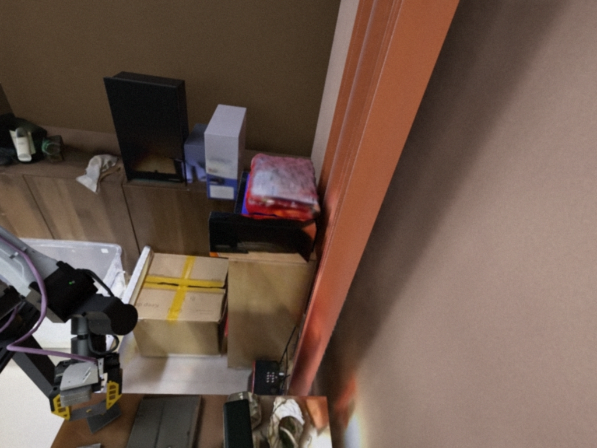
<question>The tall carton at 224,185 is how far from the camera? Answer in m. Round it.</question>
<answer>1.2</answer>
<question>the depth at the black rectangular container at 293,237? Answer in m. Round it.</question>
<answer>0.9</answer>
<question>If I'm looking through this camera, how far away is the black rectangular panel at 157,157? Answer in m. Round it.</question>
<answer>1.2</answer>
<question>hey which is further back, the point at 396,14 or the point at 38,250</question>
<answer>point at 38,250</answer>
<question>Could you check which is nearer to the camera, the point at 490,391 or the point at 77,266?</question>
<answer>point at 490,391</answer>
